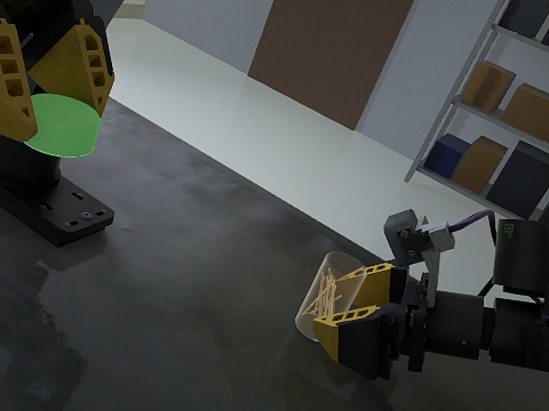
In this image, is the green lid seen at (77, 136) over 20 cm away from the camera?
yes
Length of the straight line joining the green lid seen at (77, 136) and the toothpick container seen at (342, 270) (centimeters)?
31.0
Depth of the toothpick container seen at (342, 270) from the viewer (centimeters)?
56.8
